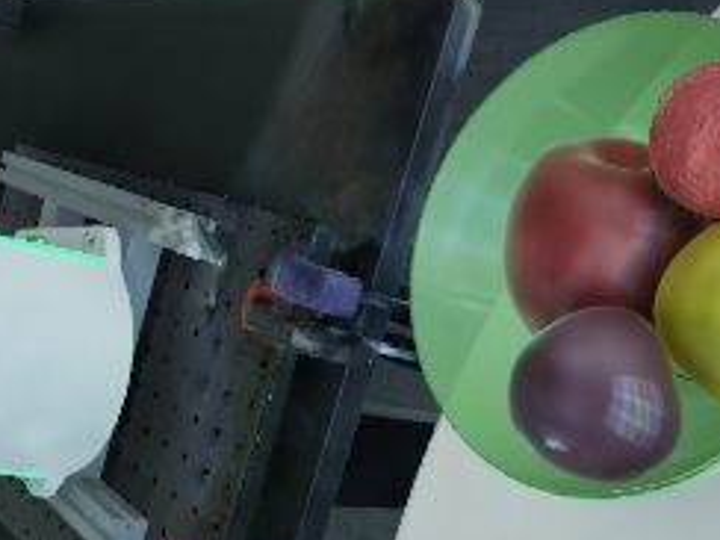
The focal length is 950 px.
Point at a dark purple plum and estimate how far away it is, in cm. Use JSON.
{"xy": [630, 411], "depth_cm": 27.6}
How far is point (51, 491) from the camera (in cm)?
63.2
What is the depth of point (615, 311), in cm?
29.2
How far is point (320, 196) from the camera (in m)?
0.56
